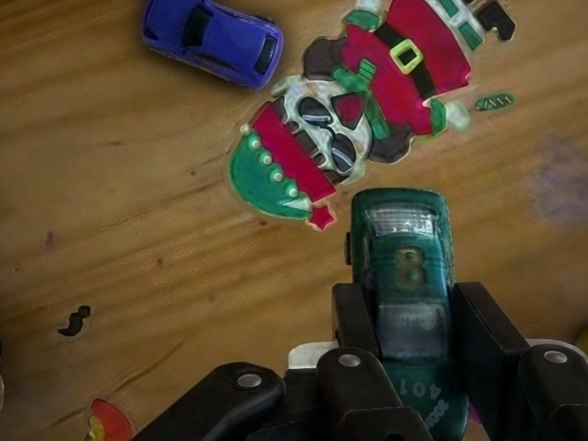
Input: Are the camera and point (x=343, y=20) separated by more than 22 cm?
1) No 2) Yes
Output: 2
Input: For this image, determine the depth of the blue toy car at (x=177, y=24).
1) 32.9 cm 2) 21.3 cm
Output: 1
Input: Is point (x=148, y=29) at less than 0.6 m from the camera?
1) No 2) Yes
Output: 2
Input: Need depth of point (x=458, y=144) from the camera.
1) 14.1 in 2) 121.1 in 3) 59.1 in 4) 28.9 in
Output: 1
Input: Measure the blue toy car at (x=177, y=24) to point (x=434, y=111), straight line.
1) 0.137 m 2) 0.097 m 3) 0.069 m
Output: 1
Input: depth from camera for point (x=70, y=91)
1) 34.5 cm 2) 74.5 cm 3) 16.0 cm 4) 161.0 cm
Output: 1
